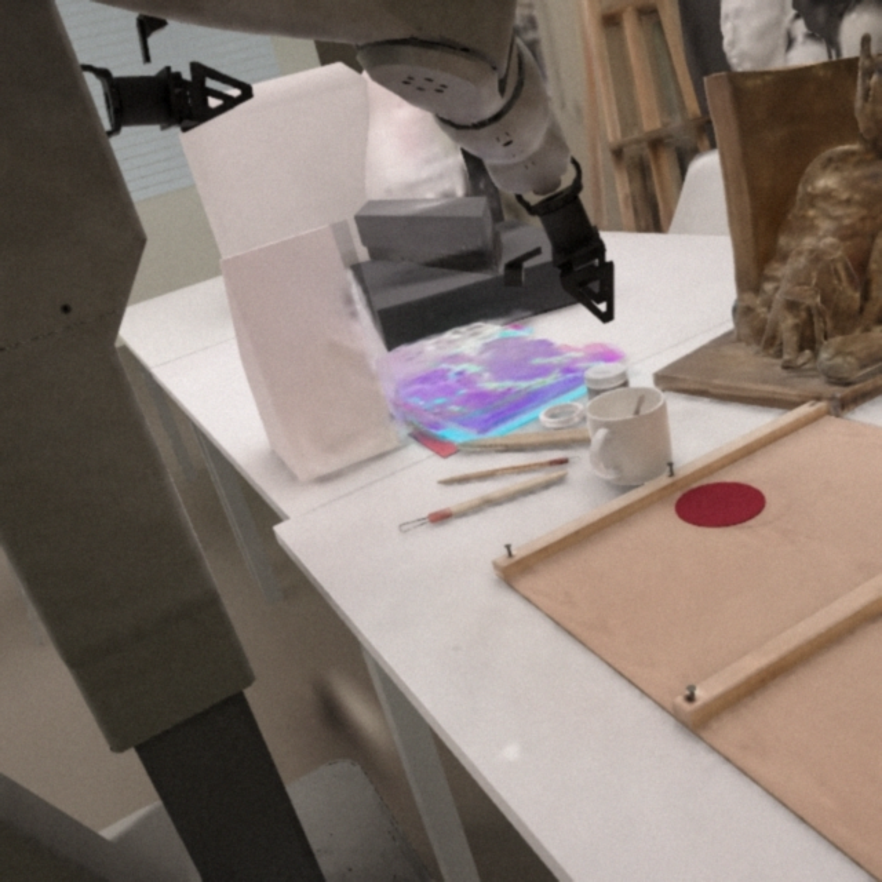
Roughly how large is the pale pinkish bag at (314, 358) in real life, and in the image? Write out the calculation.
Physical size ≈ 33.0 cm
Edges: (279, 241), (347, 465)
Apparent size = √((347 - 279)² + (465 - 241)²) = 234 px
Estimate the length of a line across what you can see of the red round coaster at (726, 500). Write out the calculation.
Physical size ≈ 8.9 cm
Edges: (675, 505), (764, 505)
Apparent size = 764 - 675 = 89 px
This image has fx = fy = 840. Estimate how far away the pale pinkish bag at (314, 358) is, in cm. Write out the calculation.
Distance = focal length · physical size / apparent size = 840 · 33.0 / 234 = 118.5 cm
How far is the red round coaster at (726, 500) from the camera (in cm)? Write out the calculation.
Distance = focal length · physical size / apparent size = 840 · 8.9 / 89 = 84.0 cm
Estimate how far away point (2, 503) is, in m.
0.727
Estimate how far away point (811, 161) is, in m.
1.178
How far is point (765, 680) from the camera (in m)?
0.624
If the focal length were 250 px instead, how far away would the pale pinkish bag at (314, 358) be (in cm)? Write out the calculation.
Distance = focal length · physical size / apparent size = 250 · 33.0 / 234 = 35.3 cm
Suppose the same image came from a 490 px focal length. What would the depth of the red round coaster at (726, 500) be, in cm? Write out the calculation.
Distance = focal length · physical size / apparent size = 490 · 8.9 / 89 = 49.0 cm
